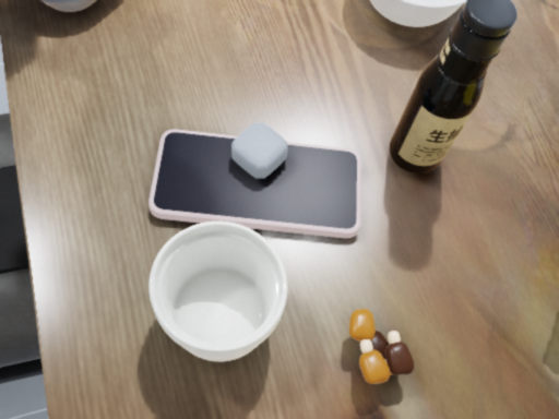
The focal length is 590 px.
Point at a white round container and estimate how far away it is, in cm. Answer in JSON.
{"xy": [246, 294], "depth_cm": 42.1}
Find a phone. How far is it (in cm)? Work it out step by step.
Pixel: (328, 175)
Edges: (154, 172), (361, 194)
Apparent span = √((361 - 154)² + (194 - 172)²) = 208 px
Actual span ≈ 15.9 cm
Distance = focal length × actual span / apparent span = 590 × 15.9 / 208 = 45.1 cm
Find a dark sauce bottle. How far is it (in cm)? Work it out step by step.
Pixel: (452, 73)
Edges: (424, 68), (480, 96)
Apparent span = √((480 - 424)² + (96 - 68)²) = 63 px
Actual span ≈ 4.2 cm
Distance = focal length × actual span / apparent span = 590 × 4.2 / 63 = 39.3 cm
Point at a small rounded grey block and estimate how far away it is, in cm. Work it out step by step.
Pixel: (249, 153)
Edges: (241, 167), (277, 132)
Apparent span = √((277 - 241)² + (167 - 132)²) = 50 px
Actual span ≈ 3.8 cm
Distance = focal length × actual span / apparent span = 590 × 3.8 / 50 = 44.8 cm
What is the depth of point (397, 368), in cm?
38.4
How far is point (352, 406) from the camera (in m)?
0.399
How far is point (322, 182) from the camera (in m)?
0.460
